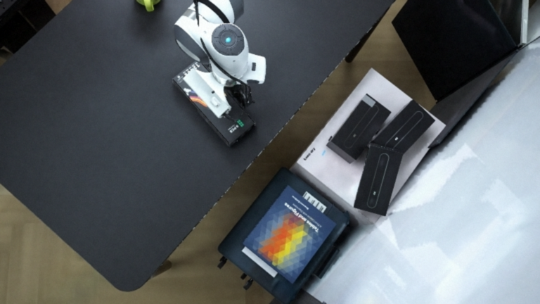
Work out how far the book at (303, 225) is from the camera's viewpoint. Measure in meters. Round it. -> 1.5
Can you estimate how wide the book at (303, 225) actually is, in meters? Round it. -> 0.2
